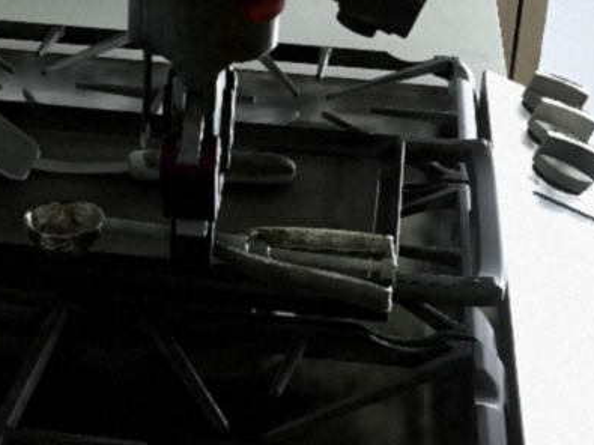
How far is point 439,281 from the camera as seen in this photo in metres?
0.761

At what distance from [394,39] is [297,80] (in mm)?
193

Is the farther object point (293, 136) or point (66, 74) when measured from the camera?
point (66, 74)

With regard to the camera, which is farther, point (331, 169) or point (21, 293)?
point (331, 169)

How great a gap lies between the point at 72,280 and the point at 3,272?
0.140 ft

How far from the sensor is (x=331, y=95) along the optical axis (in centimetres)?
110.1

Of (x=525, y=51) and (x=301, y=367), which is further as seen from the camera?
(x=525, y=51)

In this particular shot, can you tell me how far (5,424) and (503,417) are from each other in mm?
268

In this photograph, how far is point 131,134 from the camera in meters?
0.965

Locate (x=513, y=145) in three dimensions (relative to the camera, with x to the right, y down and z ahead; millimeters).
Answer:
(178, -64, 1064)

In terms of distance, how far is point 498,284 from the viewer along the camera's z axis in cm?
75.8

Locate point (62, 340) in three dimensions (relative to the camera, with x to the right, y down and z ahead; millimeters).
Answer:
(-158, 79, 870)

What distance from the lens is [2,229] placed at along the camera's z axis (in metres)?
0.822

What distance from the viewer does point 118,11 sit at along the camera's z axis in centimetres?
140.2

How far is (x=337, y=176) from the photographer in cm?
91.8

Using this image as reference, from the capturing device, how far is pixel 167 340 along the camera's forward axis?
29.44 inches

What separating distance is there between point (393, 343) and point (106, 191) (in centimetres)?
23.1
